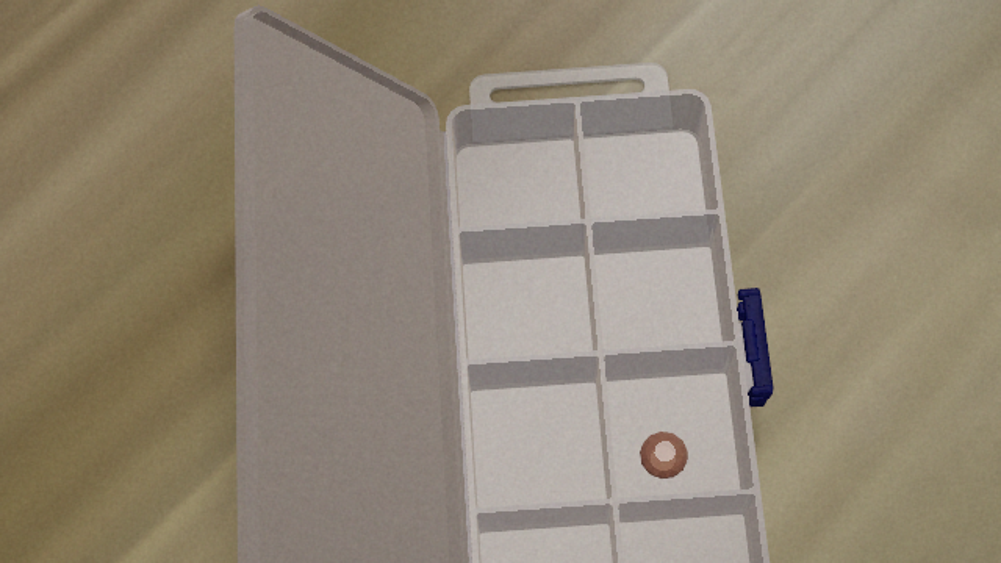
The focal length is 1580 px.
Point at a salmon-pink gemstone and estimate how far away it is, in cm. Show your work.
Pixel: (671, 449)
Edge pixels: (640, 455), (687, 455)
Size in pixels = 687 - 640 = 47 px
Actual size ~ 1.1 cm
Depth = focal length * actual size / size in pixels = 1580 * 1.1 / 47 = 37.0 cm
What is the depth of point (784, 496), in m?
0.368
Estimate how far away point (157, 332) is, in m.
0.386
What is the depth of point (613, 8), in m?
0.415
